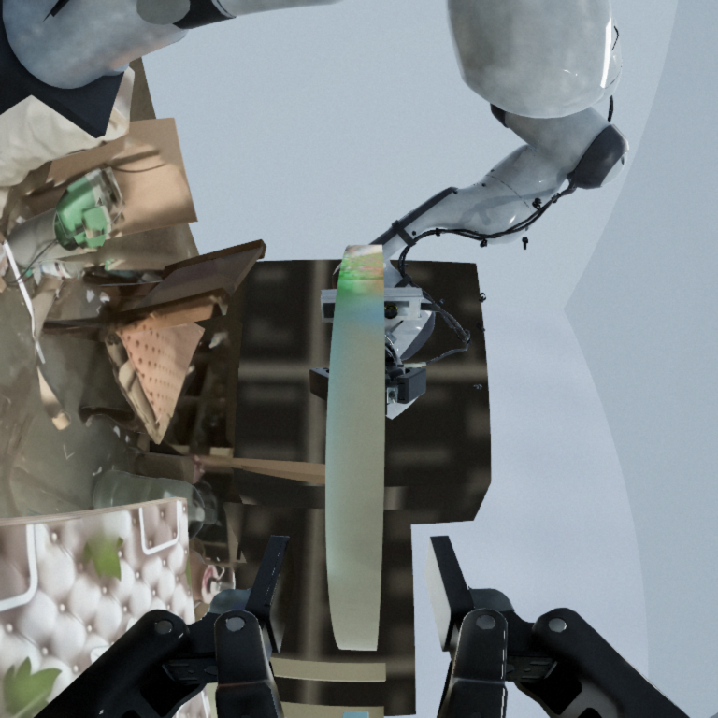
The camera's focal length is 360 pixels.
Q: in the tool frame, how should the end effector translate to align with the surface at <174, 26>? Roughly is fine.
left by 12 cm, then up by 28 cm

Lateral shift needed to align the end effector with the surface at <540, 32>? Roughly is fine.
right by 9 cm

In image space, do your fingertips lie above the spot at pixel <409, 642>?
yes

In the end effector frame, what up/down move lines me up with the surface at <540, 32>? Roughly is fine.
up by 23 cm

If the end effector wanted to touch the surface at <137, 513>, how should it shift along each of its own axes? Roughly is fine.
left by 22 cm, then down by 11 cm, then forward by 15 cm

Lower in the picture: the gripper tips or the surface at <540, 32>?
the gripper tips

